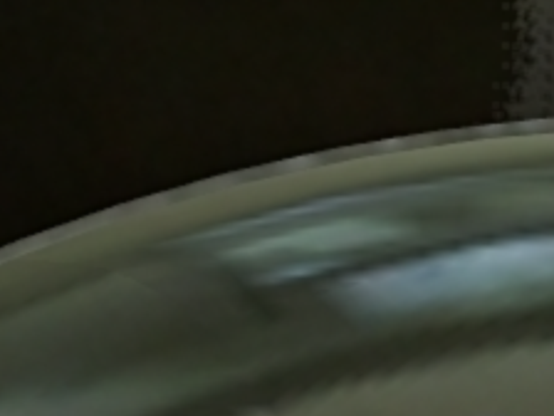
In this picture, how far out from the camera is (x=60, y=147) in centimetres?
35.2

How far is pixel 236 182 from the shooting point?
0.309 meters

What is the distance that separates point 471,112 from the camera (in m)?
0.356

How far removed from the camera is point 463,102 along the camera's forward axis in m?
0.357

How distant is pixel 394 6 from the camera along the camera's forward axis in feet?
1.234

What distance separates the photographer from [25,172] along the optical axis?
348 millimetres

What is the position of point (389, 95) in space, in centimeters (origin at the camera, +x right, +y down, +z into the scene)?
(1.6, -1.6, 35.9)

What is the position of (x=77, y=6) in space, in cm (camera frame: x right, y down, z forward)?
(-3.0, -3.0, 37.8)

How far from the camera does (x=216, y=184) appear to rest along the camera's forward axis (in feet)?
1.011

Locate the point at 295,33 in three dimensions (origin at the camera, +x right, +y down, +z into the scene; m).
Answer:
(0.003, -0.026, 0.371)

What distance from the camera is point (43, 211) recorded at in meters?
0.341

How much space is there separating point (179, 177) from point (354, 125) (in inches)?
1.05

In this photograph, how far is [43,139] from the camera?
35.3 centimetres
